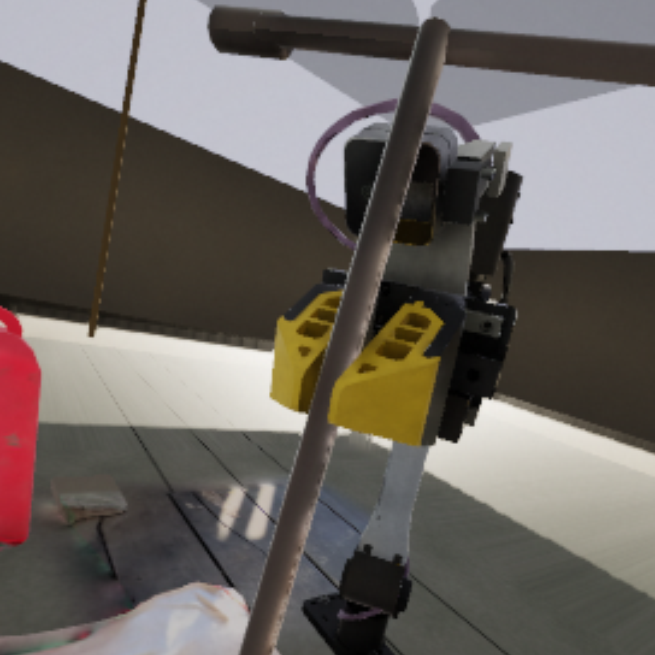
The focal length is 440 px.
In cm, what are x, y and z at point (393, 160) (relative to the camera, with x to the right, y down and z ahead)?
(2.4, -5.5, 15.9)

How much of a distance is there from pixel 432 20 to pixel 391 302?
0.103 meters

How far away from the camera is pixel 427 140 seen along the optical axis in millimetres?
173

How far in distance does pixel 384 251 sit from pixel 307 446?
0.240ft

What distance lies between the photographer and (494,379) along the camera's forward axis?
0.195m

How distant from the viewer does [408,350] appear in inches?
6.23

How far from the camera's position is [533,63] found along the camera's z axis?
0.156 metres

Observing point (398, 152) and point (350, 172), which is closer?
point (398, 152)

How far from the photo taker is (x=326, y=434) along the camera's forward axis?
0.150 m

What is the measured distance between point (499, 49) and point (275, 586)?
19.8 cm

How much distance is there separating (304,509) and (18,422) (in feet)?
2.098

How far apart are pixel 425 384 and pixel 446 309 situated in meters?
0.043

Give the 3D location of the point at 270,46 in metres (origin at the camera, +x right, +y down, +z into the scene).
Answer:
(-0.021, -0.111, 0.198)

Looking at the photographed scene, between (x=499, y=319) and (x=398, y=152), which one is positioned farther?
(x=499, y=319)

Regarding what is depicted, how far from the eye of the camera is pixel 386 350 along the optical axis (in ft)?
0.532

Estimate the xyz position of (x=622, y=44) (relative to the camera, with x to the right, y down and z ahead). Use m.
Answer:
(0.093, -0.086, 0.145)

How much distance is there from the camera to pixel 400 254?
225 mm

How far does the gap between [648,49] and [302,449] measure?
166mm

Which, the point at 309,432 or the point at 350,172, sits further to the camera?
the point at 350,172

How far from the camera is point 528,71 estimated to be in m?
0.159

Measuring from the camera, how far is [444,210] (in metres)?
0.188
